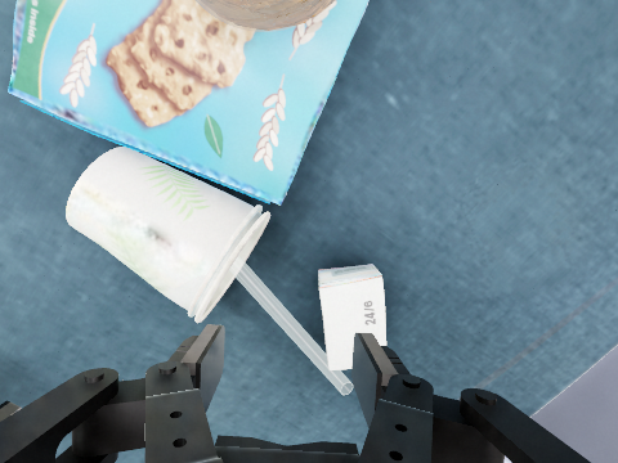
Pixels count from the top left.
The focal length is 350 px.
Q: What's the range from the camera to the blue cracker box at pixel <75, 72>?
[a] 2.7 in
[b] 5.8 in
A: b
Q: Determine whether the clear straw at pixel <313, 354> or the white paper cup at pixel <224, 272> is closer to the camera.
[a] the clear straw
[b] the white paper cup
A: b
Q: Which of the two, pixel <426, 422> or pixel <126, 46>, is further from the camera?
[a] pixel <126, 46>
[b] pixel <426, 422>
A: a
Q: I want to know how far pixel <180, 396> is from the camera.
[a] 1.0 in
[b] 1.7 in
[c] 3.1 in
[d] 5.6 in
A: c
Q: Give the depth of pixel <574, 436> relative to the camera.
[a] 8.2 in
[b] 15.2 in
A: b
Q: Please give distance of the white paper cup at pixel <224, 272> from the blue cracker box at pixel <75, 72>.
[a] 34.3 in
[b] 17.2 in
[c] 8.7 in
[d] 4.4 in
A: d
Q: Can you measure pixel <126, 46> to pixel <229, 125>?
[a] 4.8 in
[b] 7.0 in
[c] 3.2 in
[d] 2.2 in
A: d
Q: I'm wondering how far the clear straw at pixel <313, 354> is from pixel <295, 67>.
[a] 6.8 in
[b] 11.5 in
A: a
